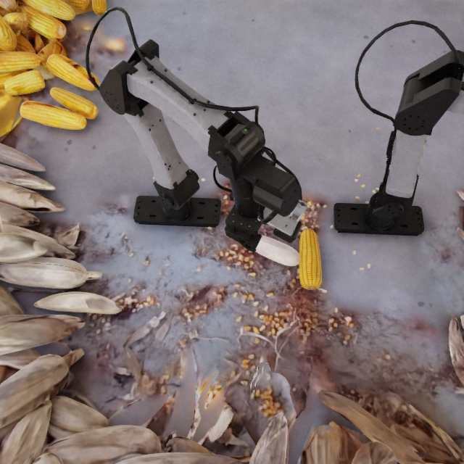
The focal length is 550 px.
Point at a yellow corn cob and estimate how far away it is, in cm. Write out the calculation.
Location: (309, 244)
Edge pixels: (300, 259), (320, 259)
Apparent span = 320 - 300 = 20 px
Actual span ≈ 4.3 cm
Distance from the camera = focal length · actual span / apparent span = 550 · 4.3 / 20 = 118.2 cm
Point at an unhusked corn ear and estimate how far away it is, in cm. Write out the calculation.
Location: (282, 252)
Edge pixels: (274, 261), (283, 242)
Apparent span = √((283 - 274)² + (261 - 242)²) = 21 px
Actual span ≈ 4.5 cm
Distance from the camera = focal length · actual span / apparent span = 550 · 4.5 / 21 = 117.9 cm
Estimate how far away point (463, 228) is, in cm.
124.9
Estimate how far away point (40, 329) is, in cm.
108.9
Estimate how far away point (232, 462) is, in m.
0.940
